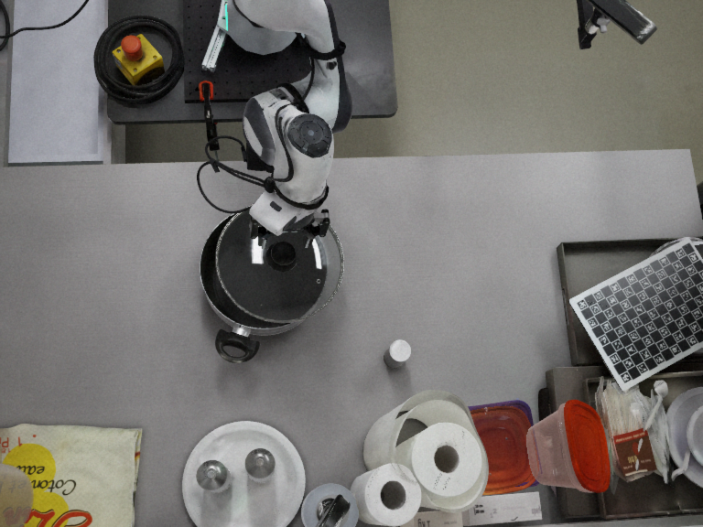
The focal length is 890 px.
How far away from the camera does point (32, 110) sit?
2054mm

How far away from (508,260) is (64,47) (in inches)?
45.21

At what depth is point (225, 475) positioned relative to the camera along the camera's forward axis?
147.6 cm

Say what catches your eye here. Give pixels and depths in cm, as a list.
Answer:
- plastic container (546, 435): 160.0 cm
- checkerboard calibration board (646, 309): 174.1 cm

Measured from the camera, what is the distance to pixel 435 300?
1.806 meters

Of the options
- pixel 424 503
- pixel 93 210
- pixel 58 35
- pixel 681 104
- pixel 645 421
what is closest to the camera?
pixel 424 503

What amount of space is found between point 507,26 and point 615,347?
1643mm

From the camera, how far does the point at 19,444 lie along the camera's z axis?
165.1cm

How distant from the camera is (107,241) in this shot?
1778 mm

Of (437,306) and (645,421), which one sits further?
(437,306)

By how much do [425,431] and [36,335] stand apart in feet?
2.564

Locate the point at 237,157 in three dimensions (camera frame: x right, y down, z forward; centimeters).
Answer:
(-36.0, -33.4, 282.1)

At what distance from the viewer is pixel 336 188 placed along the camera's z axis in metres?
1.852

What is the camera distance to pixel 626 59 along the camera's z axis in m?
3.046

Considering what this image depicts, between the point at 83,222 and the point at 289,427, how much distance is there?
0.579m

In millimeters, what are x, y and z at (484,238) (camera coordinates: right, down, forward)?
(276, -52, 1852)

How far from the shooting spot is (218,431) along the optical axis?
1677 millimetres

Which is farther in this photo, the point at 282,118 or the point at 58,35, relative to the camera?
the point at 58,35
